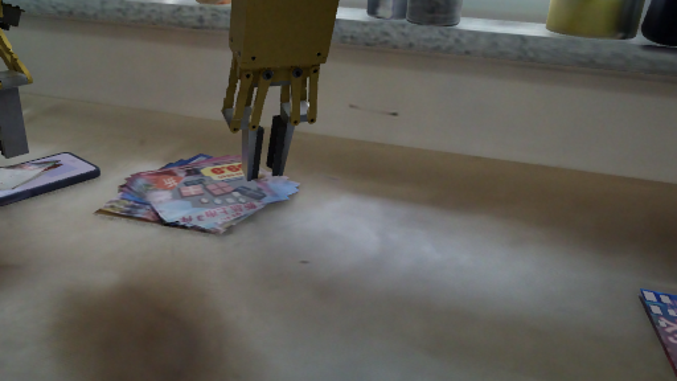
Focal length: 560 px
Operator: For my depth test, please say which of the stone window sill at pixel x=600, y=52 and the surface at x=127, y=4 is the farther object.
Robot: the surface at x=127, y=4
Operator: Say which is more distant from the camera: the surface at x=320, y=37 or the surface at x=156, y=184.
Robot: the surface at x=156, y=184
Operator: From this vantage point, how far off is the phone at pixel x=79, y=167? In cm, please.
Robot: 64.5 cm
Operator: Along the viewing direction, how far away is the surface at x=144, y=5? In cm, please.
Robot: 80.3 cm
